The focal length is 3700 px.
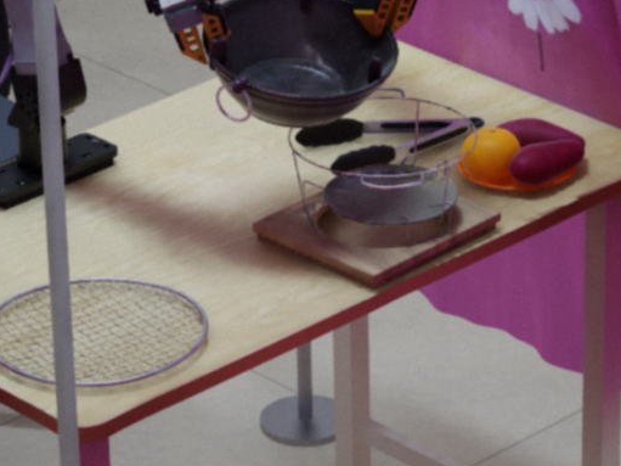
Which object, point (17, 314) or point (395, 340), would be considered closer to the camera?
point (17, 314)

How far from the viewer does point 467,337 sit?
5881mm

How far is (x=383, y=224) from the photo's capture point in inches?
175.89

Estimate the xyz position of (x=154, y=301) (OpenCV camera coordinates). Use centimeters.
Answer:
(-18.6, 8.1, 442.4)

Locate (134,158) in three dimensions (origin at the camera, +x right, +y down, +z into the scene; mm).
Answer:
(-227, -96, 4777)

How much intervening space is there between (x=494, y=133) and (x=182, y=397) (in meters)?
0.65

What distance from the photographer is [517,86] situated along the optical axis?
4950mm

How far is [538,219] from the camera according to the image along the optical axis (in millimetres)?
4601

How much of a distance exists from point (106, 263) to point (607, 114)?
730 millimetres

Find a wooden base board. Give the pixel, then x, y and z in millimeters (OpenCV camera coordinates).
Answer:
(374, 264), at (77, 38, 4444)

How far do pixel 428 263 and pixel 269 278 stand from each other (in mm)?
196

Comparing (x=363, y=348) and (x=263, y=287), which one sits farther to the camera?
(x=363, y=348)

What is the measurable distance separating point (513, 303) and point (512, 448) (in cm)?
48.4

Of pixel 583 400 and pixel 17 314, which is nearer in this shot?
pixel 17 314

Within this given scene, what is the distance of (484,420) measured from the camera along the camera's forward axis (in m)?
5.64

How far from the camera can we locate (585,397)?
16.110ft

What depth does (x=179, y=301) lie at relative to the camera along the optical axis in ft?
14.51

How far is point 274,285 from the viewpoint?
445.4 centimetres

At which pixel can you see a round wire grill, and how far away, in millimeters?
(124, 280), 4449 millimeters

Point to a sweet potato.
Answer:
(545, 156)
